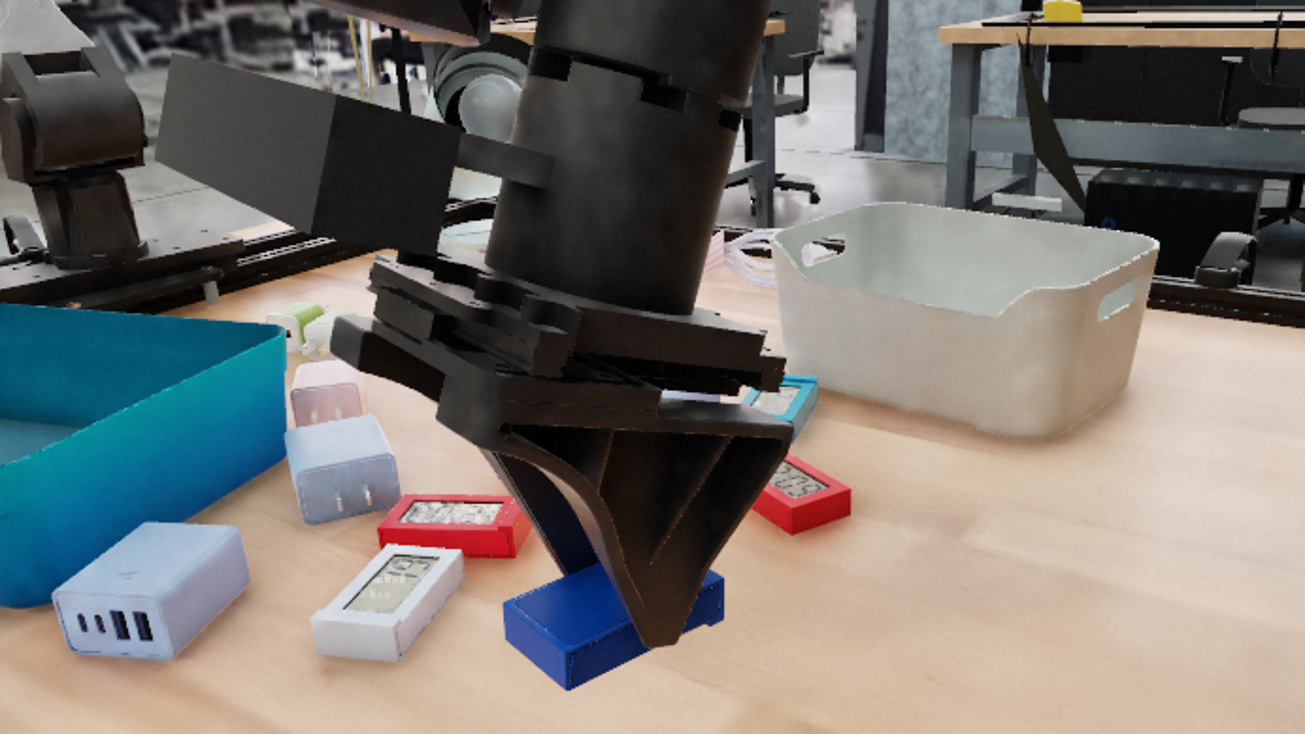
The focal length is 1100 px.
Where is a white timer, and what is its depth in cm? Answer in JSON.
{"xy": [413, 576], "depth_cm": 44.1}
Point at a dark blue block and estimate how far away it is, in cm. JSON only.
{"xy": [561, 621], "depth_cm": 32.3}
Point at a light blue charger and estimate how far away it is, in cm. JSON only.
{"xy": [159, 593], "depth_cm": 40.6}
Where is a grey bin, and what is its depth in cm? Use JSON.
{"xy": [1057, 338], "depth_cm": 54.2}
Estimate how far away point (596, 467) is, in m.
0.271
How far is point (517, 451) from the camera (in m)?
0.247
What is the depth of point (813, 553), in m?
0.474
